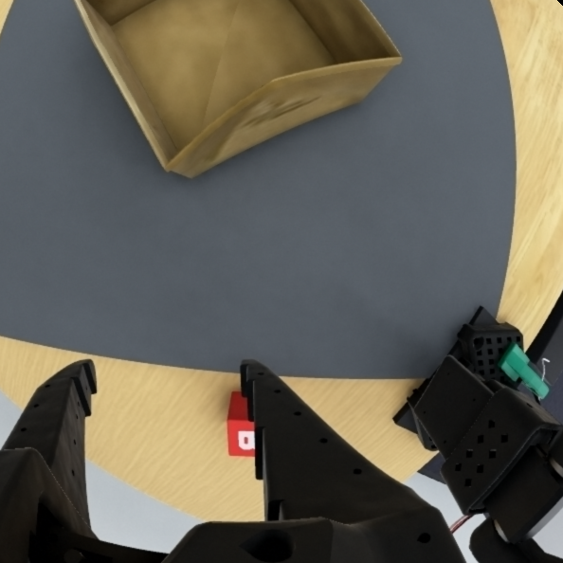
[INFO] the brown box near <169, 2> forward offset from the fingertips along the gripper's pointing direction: 0.07 m
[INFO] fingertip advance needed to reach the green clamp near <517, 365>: 0.04 m
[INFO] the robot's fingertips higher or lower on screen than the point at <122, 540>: higher
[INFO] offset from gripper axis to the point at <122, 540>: left by 0.17 m; down by 0.38 m
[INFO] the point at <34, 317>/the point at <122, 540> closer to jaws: the point at <34, 317>
